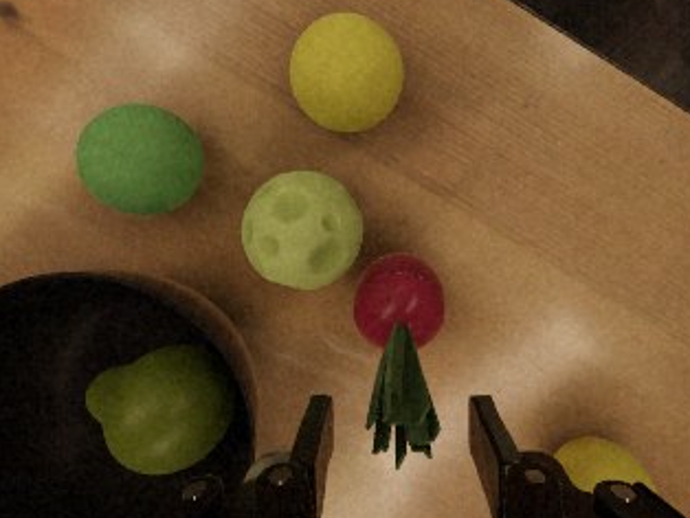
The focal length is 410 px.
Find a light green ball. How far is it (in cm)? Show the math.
Pixel: (315, 244)
Endpoints: (242, 230), (362, 230)
Size in pixels = 362 - 242 = 120 px
True size: about 6.1 cm
Distance = focal length * true size / size in pixels = 410 * 6.1 / 120 = 20.8 cm
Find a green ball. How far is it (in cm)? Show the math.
Pixel: (150, 143)
Endpoints: (139, 103), (139, 215)
Size in pixels = 215 - 103 = 112 px
True size: about 5.7 cm
Distance = focal length * true size / size in pixels = 410 * 5.7 / 112 = 20.9 cm
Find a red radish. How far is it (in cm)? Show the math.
Pixel: (394, 317)
Endpoints: (398, 272), (398, 469)
Size in pixels = 469 - 272 = 197 px
True size: about 8.9 cm
Distance = focal length * true size / size in pixels = 410 * 8.9 / 197 = 18.5 cm
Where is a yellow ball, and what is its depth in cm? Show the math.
Pixel: (357, 51)
Endpoints: (347, 13), (347, 131)
Size in pixels = 131 - 13 = 118 px
True size: about 5.6 cm
Distance = focal length * true size / size in pixels = 410 * 5.6 / 118 = 19.5 cm
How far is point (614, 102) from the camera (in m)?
0.252
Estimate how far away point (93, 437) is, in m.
0.270
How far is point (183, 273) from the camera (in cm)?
26.5
